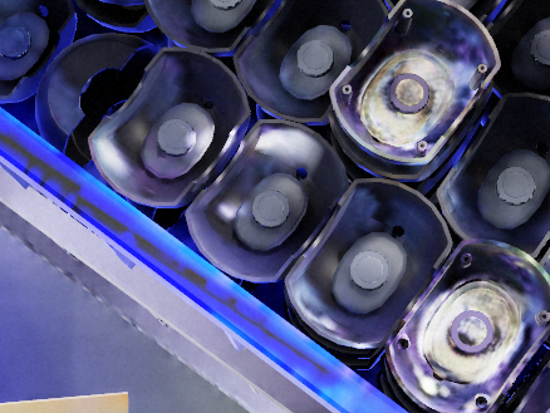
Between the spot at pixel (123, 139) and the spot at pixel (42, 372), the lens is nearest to the spot at pixel (123, 139).
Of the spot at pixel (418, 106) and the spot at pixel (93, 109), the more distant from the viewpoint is the spot at pixel (93, 109).
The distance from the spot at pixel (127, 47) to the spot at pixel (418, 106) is seven inches.
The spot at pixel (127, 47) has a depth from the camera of thirty-one inches.
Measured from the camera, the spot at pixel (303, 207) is twenty-nine inches away.
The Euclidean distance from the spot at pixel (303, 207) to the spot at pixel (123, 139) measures four inches.
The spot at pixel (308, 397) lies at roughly thirty-one inches from the camera.
